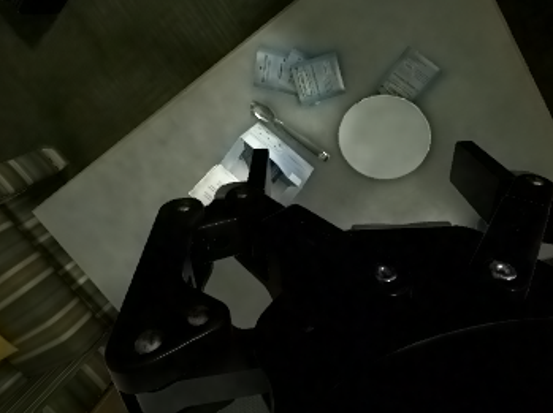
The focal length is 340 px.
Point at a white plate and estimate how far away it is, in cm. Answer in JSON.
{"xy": [396, 124], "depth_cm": 53.4}
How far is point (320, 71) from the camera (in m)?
0.534
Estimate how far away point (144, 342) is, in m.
0.067
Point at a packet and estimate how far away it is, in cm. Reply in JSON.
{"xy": [411, 79], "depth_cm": 50.4}
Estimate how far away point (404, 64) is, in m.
0.499
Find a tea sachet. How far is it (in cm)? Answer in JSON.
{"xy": [312, 87], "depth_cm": 54.8}
